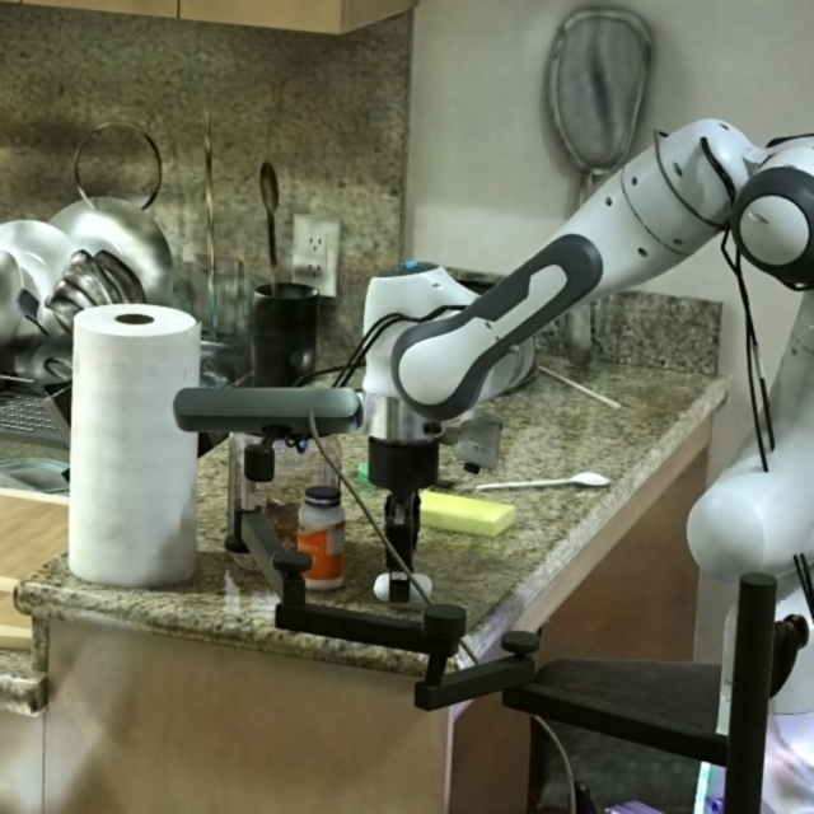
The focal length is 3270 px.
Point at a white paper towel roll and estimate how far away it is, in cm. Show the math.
Pixel: (110, 485)
Edge pixels: (131, 588), (137, 304)
Size in the image = √((137 − 131)² + (588 − 304)²) = 284 px
Real size ≈ 30.5 cm
Depth = focal length × real size ÷ size in the image = 3270 × 30.5 ÷ 284 = 351.2 cm
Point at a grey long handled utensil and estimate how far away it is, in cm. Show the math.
Pixel: (607, 54)
Edge pixels: (549, 96), (635, 117)
Size in the image = √((635 − 549)² + (117 − 96)²) = 89 px
Real size ≈ 12.2 cm
Depth = focal length × real size ÷ size in the image = 3270 × 12.2 ÷ 89 = 448.2 cm
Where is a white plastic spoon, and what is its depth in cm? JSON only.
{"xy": [592, 477], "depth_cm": 391.8}
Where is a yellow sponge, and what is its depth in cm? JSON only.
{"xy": [464, 511], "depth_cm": 373.3}
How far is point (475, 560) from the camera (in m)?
3.634
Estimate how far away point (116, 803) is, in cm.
355.1
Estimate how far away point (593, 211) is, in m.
3.205
